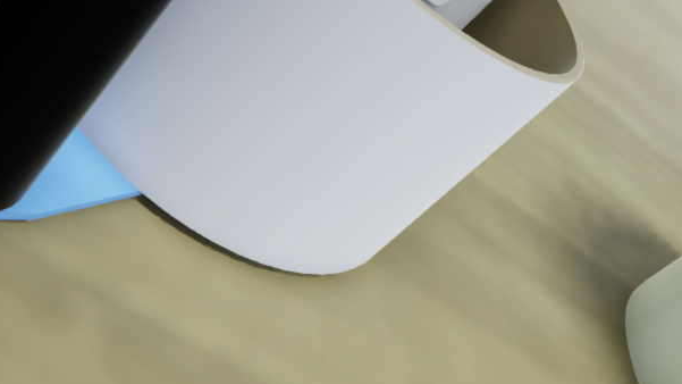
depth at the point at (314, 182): 13 cm.
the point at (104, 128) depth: 13 cm.
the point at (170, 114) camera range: 13 cm.
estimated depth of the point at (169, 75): 13 cm.
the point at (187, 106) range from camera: 13 cm.
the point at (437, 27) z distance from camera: 12 cm.
